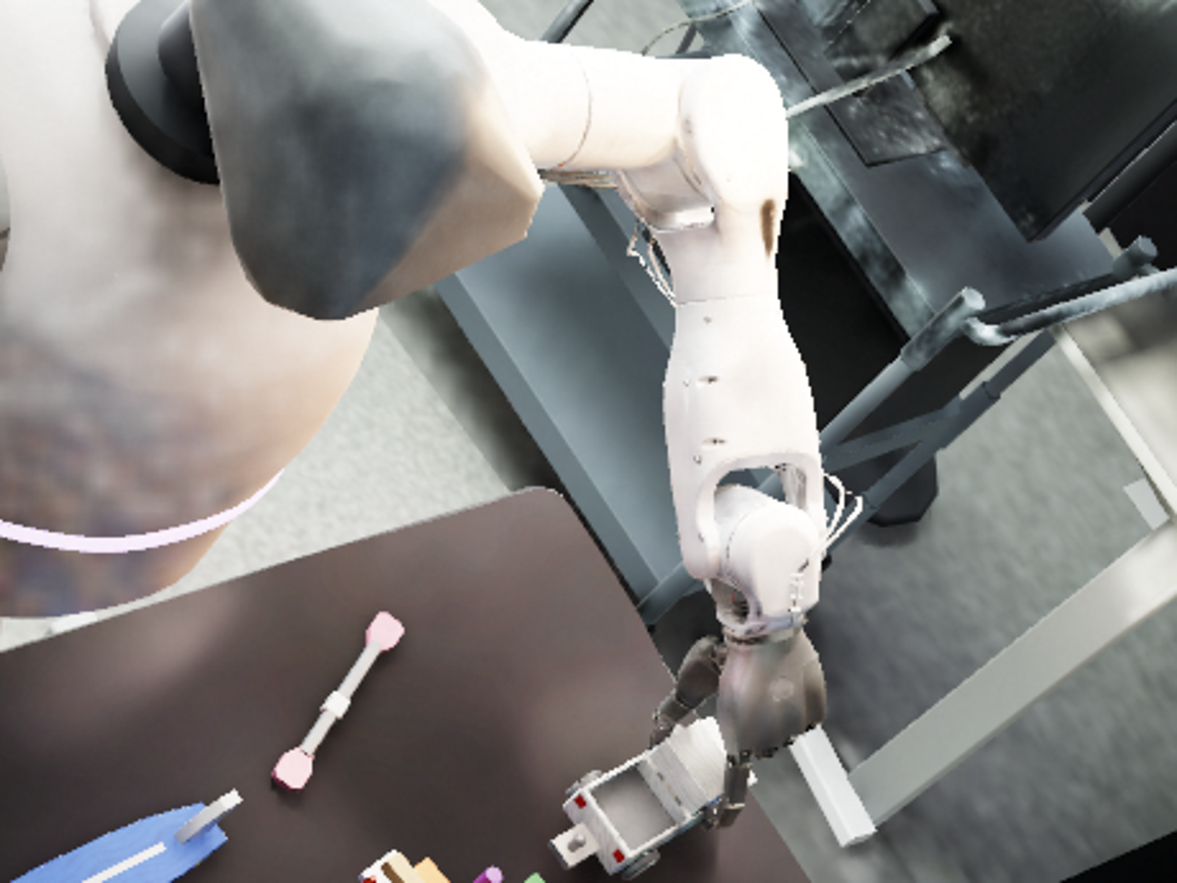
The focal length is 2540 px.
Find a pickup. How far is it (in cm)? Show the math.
Position in the image: (651, 799)
Edge pixels: (620, 765), (667, 841)
Size in the image = √((667 − 620)² + (841 − 765)²) = 89 px
Actual size ≈ 7.4 cm
Depth = focal length × actual size / size in the image = 2540 × 7.4 / 89 = 211.2 cm
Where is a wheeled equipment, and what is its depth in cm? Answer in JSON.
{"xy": [973, 93], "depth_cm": 288.8}
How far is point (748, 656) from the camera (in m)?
2.006
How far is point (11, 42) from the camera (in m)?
1.501
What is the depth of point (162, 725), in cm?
194.1
